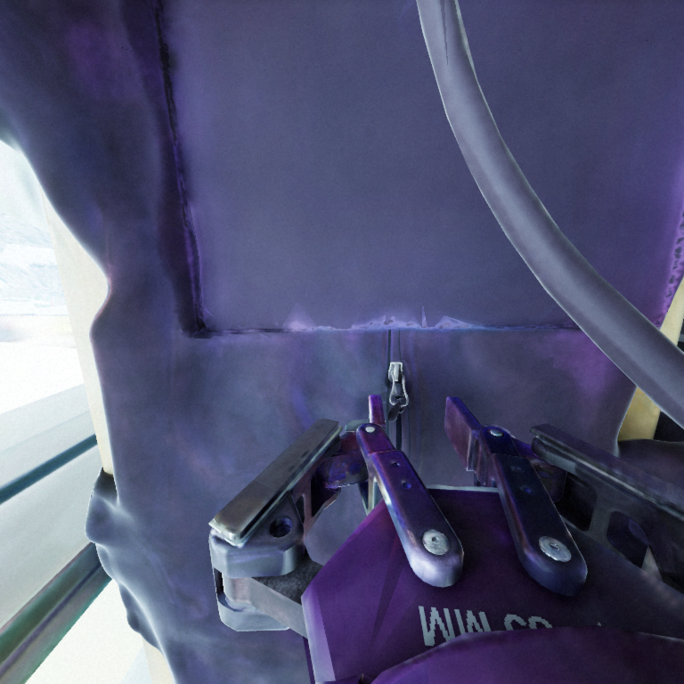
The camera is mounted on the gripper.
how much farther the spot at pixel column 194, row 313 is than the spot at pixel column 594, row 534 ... 97 mm.
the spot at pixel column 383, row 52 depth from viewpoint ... 155 mm.
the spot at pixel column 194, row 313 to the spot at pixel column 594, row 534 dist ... 225 mm.
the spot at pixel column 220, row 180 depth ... 175 mm.
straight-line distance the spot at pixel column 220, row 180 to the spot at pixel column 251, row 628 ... 211 mm.
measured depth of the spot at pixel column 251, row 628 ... 71 mm.
